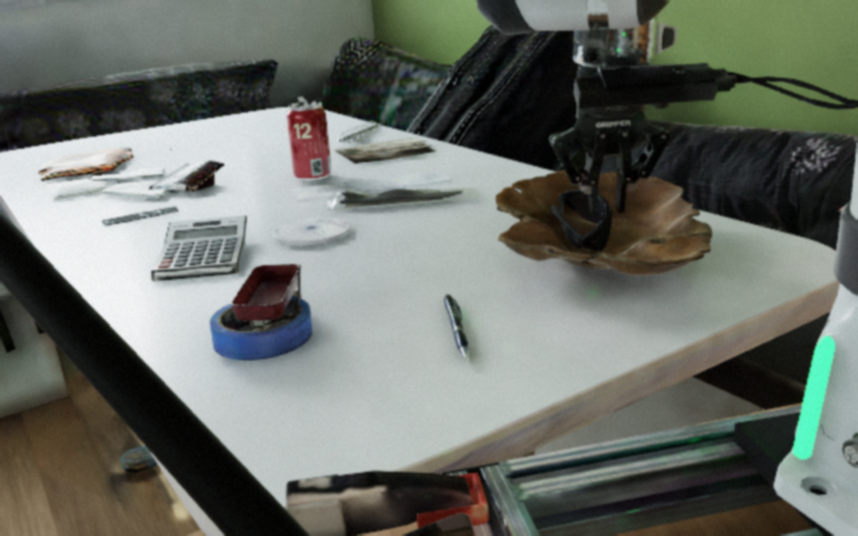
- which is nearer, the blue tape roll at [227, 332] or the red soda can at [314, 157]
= blue tape roll
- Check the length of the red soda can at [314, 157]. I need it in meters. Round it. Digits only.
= 0.14
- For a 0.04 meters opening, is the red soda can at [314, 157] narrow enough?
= No
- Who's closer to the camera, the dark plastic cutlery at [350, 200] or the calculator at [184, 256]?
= calculator
